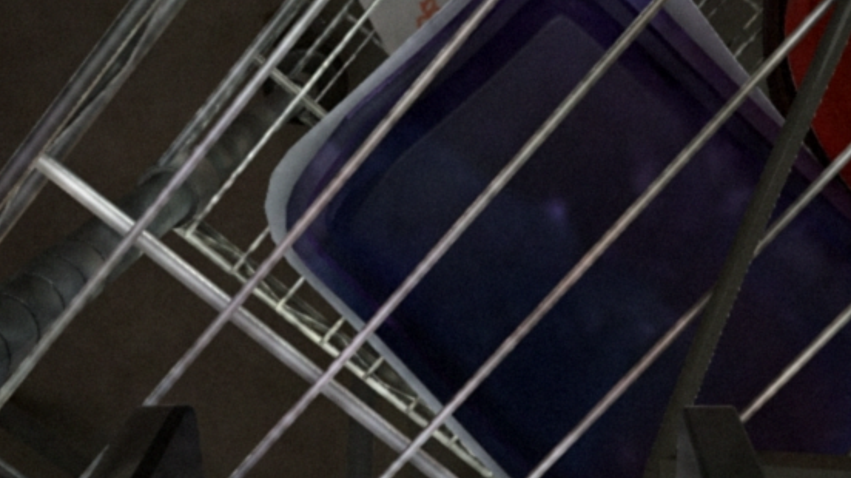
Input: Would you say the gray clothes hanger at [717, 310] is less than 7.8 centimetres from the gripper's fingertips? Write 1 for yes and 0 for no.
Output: 0
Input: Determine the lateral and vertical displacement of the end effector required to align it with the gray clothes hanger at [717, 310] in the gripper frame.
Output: 6.4 centimetres to the right and 2.7 centimetres down
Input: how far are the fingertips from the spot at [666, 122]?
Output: 32.8 centimetres
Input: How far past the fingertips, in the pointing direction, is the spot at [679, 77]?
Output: 33.1 centimetres
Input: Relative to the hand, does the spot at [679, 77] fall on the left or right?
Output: Right
